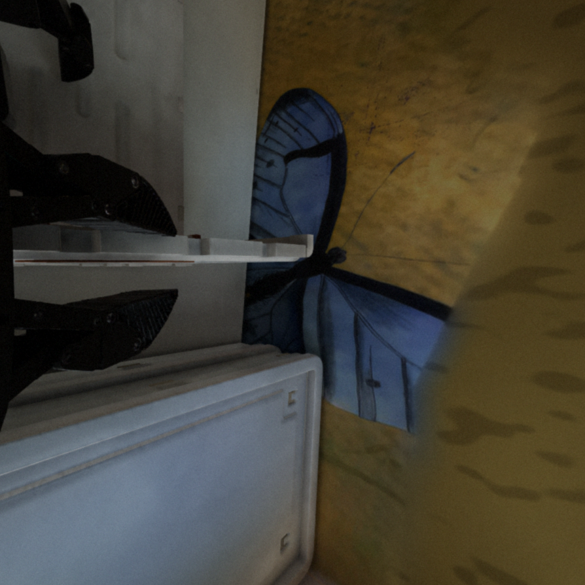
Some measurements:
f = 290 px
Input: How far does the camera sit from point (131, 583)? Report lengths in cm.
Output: 29.8 centimetres
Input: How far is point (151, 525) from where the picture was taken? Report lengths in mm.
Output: 307 millimetres
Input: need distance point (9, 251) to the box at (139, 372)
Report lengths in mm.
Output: 335 millimetres
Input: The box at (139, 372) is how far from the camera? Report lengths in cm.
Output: 36.2 centimetres
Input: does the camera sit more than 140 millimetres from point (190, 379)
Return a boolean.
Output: true
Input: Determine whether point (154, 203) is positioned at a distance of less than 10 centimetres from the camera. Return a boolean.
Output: false
